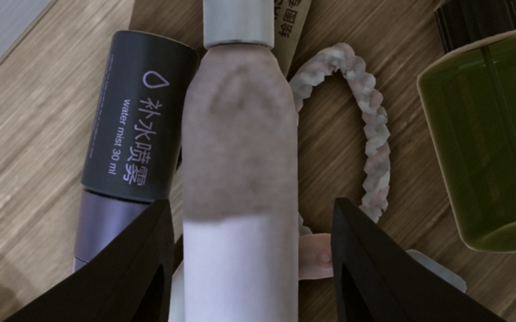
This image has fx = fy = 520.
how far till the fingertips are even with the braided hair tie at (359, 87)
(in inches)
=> Approximately 2 in
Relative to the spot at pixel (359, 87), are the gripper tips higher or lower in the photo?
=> Lower
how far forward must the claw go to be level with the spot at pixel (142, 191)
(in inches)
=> Approximately 1 in
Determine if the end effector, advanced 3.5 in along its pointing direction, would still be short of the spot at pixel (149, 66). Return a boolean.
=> False
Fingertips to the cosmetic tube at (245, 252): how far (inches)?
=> Approximately 1 in
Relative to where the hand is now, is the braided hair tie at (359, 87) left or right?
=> Right
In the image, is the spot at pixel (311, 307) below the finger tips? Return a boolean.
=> True
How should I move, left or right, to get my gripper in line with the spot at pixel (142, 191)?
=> Left
